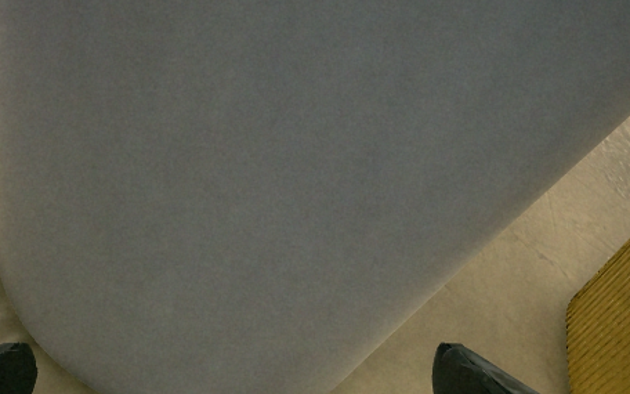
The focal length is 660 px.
(1) the depth at the point at (457, 282)?
[a] 0.394 metres [b] 0.845 metres [c] 1.814 metres
Solution: [a] 0.394 metres
(2) What distance separates the point at (583, 0) from the camera?
[a] 0.230 metres [b] 0.123 metres [c] 0.430 metres
Solution: [b] 0.123 metres
(3) does the point at (340, 86) sit closer to the lens than the point at (289, 212) does
[a] No [b] Yes
Solution: [b] Yes
(4) What depth would a depth sensor at the camera report for the point at (596, 156)?
[a] 0.084 metres [b] 0.159 metres [c] 0.572 metres [d] 0.301 metres
Solution: [c] 0.572 metres
(5) Let me know the depth of the point at (282, 140).
[a] 0.424 metres [b] 0.716 metres [c] 0.149 metres [d] 0.252 metres
Solution: [c] 0.149 metres
(6) In this picture, how far from the camera is the point at (230, 155)?
[a] 0.272 metres [b] 0.156 metres [c] 0.475 metres [d] 0.831 metres
Solution: [b] 0.156 metres
(7) How far are the point at (340, 86) and the point at (583, 0) from each other?
[a] 0.095 metres [b] 0.048 metres [c] 0.187 metres
Solution: [b] 0.048 metres
